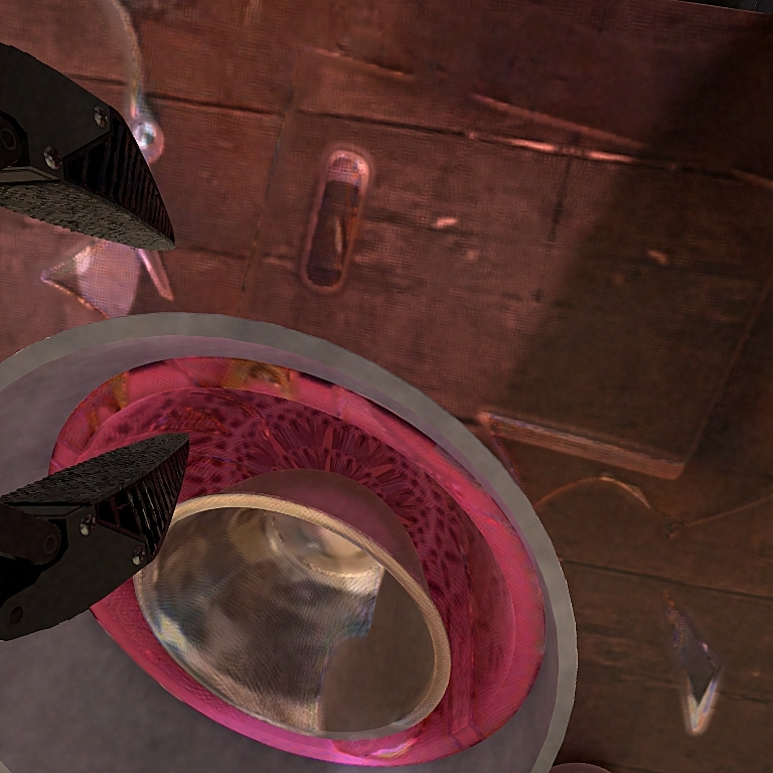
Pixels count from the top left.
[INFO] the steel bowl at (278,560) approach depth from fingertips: 15 centimeters
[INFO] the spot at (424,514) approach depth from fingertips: 13 centimeters
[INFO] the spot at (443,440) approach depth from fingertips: 9 centimeters
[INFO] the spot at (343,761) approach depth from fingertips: 10 centimeters
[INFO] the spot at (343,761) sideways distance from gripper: Right 4 centimeters
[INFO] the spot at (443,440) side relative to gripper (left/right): Right
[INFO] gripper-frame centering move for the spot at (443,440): Right 10 centimeters, down 6 centimeters
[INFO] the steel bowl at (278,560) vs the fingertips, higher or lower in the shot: Lower
